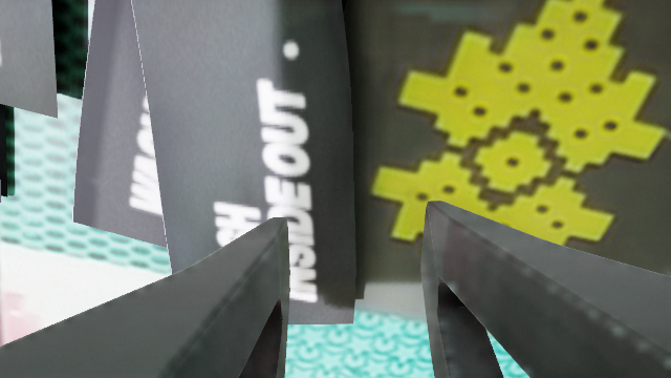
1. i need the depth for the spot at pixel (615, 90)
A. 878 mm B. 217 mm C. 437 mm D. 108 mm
D
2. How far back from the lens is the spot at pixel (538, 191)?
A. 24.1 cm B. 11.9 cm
B
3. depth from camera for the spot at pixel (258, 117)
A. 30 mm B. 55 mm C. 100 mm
C
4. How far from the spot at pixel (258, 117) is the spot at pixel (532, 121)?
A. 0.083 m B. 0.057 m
B
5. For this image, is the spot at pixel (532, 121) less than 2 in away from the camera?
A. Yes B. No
B
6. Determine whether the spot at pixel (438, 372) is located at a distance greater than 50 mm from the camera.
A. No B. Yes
B
